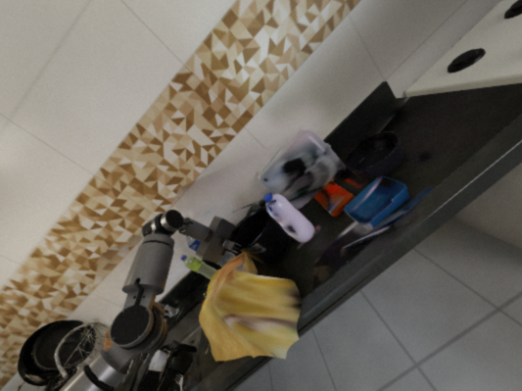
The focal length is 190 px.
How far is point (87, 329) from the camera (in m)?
1.117
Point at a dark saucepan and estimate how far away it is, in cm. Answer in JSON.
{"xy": [388, 146], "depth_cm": 74.7}
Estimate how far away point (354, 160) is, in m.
0.799
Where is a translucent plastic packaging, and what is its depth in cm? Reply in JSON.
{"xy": [320, 162], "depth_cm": 83.1}
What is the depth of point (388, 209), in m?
0.551
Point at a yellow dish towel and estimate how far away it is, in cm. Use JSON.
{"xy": [261, 322], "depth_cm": 56.1}
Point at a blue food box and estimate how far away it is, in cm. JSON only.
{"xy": [375, 207], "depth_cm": 55.9}
